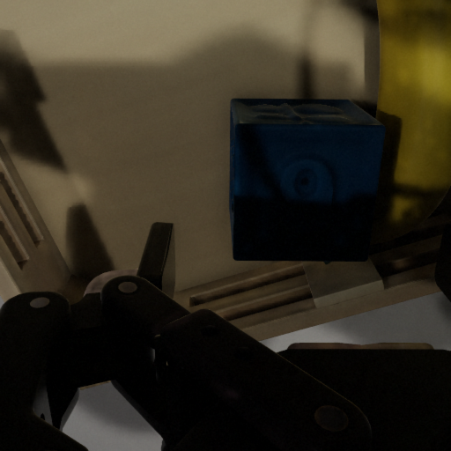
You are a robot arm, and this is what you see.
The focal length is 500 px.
Operator: Please find the distance between the blue block and the gripper's fingertips. I need it in inches. No need to be exact.
Robot: 1 inch
Operator: Please find the distance between the spot at pixel (100, 70) and the gripper's fingertips.
a: 5 inches b: 9 inches c: 2 inches
Robot: a
Operator: Please find the distance between the spot at pixel (58, 126) and the gripper's fingertips.
a: 2 inches b: 5 inches
Robot: b
Operator: Please find the distance between the spot at pixel (48, 103) and the gripper's fingertips.
a: 2 inches b: 5 inches
Robot: b
